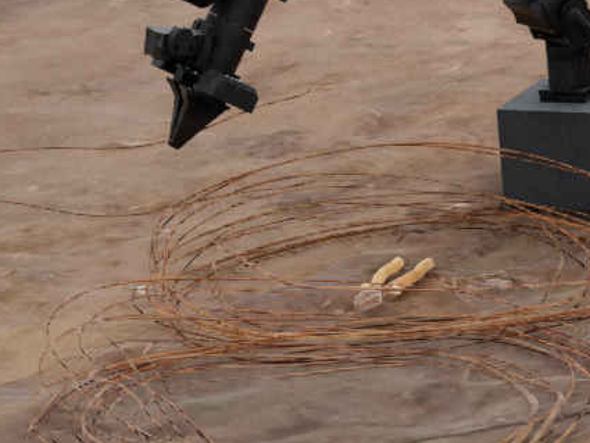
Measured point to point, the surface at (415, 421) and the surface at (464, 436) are 12 cm apart.
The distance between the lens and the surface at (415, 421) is 403 cm.
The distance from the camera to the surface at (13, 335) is 444 cm.
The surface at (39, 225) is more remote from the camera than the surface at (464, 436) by 92 cm.
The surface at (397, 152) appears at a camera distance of 505 cm.
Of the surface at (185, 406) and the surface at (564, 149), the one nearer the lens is the surface at (185, 406).
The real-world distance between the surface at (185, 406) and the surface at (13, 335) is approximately 43 cm.
